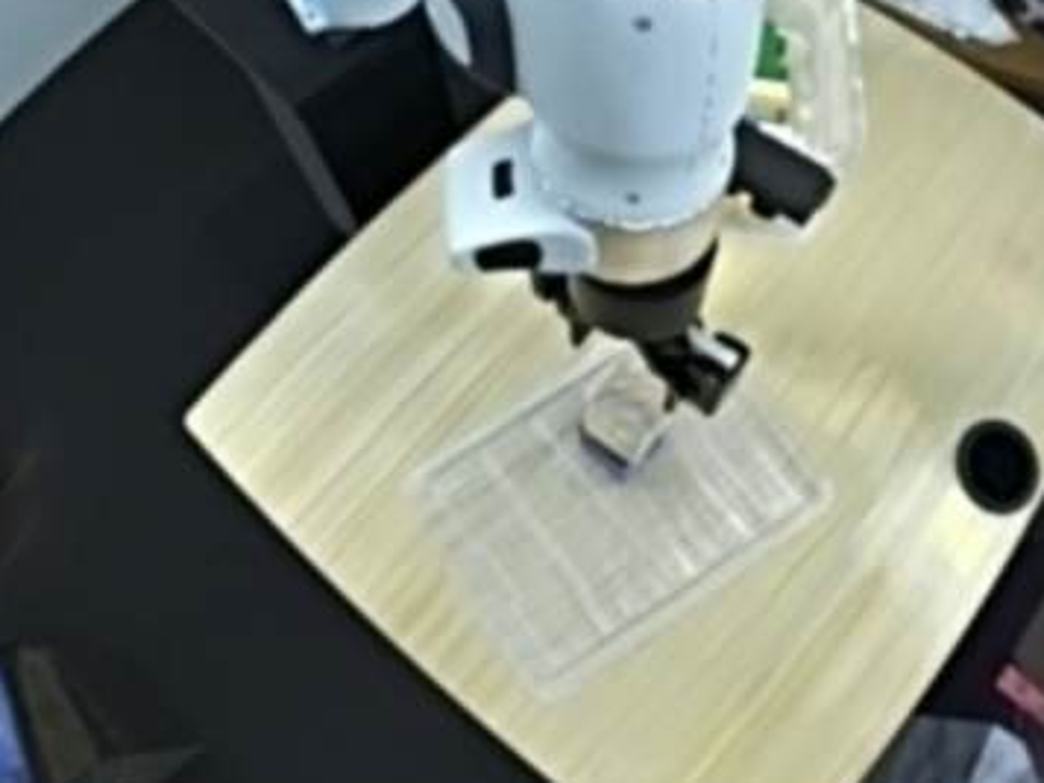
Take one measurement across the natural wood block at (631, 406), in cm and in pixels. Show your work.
True size ≈ 6.0 cm
Edges: (605, 445), (650, 381)
Size in pixels = sqrt((650 - 605)^2 + (445 - 381)^2) = 78 px
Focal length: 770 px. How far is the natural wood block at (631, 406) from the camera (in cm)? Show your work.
Depth = focal length * true size / size in pixels = 770 * 6.0 / 78 = 59.2 cm
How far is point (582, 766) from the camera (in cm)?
57.2
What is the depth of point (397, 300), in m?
0.714
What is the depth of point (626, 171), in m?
0.280
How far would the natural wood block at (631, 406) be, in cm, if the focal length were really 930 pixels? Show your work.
Depth = focal length * true size / size in pixels = 930 * 6.0 / 78 = 71.5 cm
